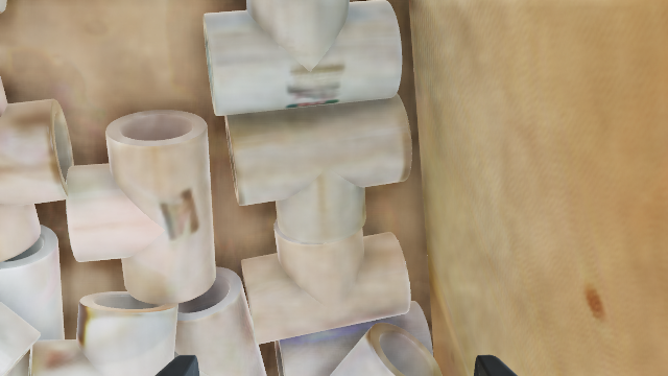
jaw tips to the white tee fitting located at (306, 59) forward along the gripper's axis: 13 cm
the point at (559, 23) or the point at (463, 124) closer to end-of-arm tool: the point at (559, 23)
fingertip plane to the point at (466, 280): 13 cm
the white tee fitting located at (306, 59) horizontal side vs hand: left
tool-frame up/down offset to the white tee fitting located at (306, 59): 1 cm up
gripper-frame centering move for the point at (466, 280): 5 cm right, then 7 cm down
